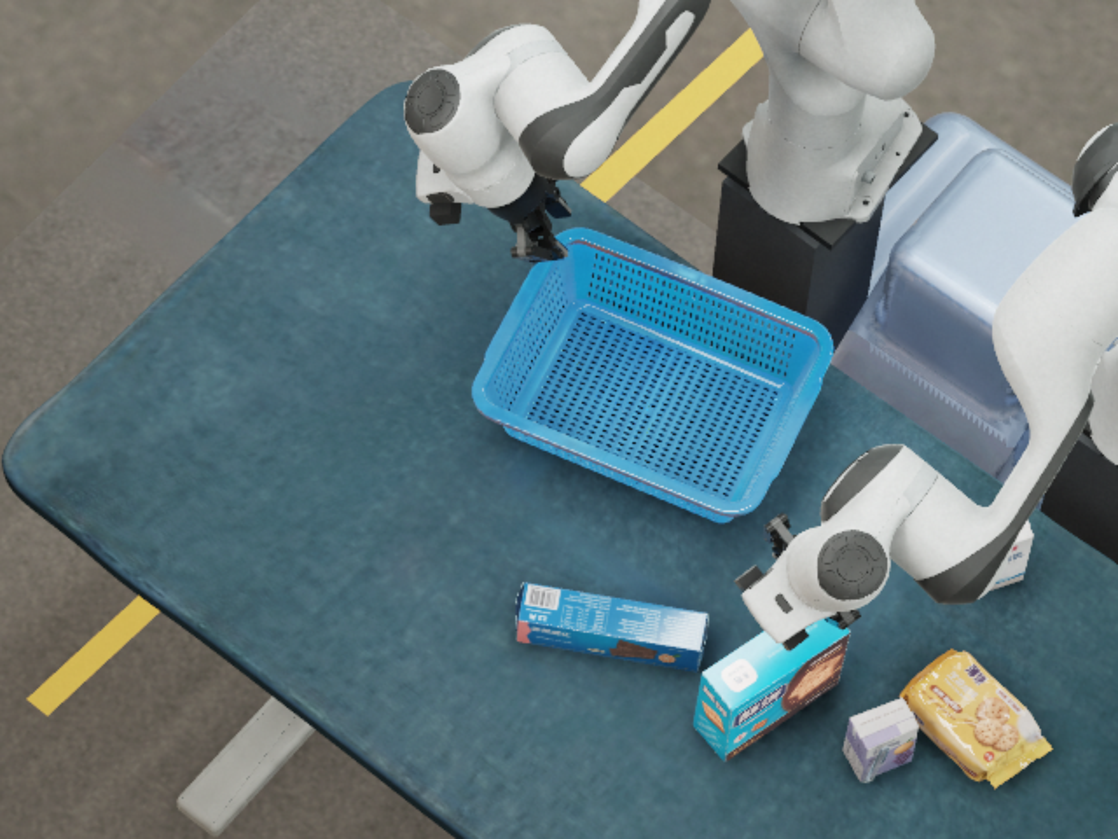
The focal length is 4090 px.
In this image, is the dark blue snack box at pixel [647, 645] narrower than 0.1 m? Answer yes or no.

yes

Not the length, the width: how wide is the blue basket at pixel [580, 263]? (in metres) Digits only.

0.35

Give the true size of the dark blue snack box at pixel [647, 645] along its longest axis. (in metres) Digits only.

0.21

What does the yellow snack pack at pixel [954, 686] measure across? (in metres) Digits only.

0.09

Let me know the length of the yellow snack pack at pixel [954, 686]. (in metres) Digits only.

0.15

